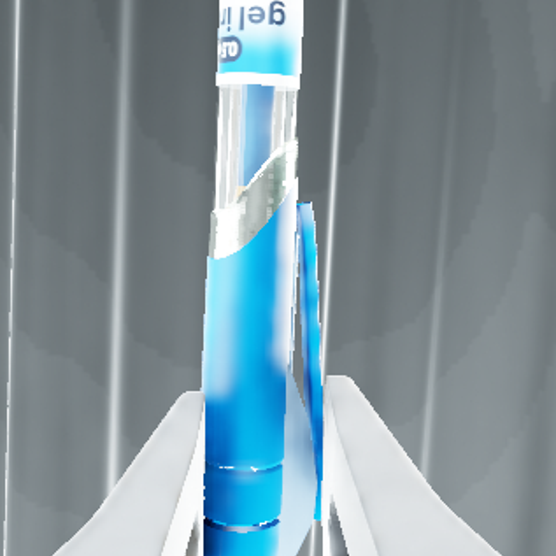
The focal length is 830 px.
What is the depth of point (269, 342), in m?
0.106
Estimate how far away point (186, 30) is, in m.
0.896
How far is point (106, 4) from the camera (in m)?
0.987
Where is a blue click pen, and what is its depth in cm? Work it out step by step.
Position in the image: (276, 507)
Endpoints: (210, 215), (313, 215)
Size in pixels = 313 - 210 = 103 px
Actual size ≈ 1.3 cm
Distance from the camera = focal length × actual size / size in pixels = 830 × 1.3 / 103 = 10.5 cm
